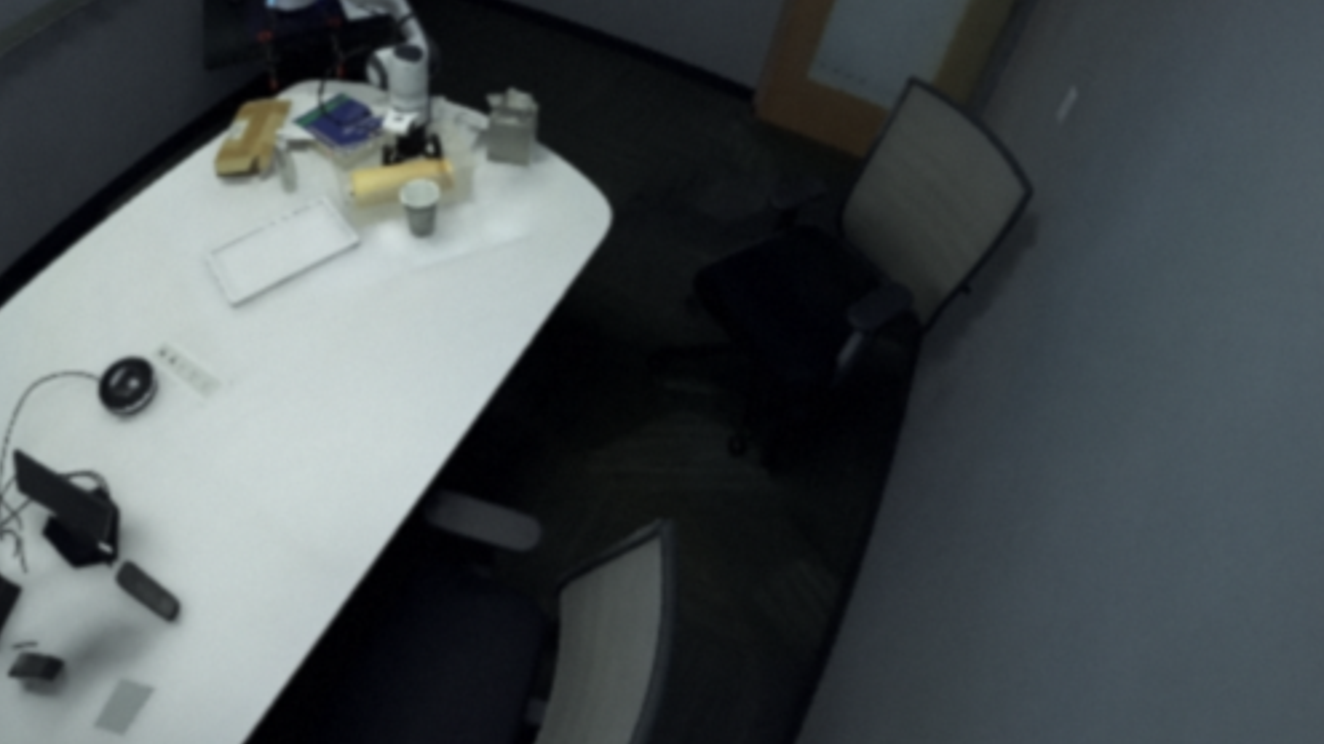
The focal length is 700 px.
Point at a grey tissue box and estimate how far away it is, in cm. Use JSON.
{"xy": [509, 119], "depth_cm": 169.3}
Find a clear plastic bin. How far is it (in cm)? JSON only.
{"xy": [373, 204], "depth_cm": 153.5}
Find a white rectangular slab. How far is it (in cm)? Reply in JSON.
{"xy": [300, 244], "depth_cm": 150.8}
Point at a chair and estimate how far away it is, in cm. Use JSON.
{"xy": [394, 710], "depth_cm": 111.3}
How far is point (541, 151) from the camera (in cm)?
182.8
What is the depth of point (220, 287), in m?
1.415
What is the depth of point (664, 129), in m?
3.191
